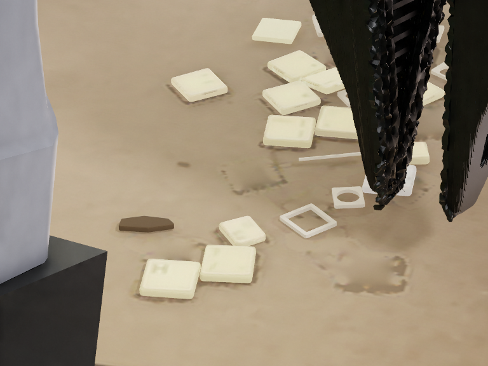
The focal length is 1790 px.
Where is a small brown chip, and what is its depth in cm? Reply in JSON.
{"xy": [130, 223], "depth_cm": 51.1}
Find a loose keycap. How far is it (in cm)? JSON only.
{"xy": [288, 134], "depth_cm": 55.0}
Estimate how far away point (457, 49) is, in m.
0.443
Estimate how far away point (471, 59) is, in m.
0.442
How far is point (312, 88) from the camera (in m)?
0.575
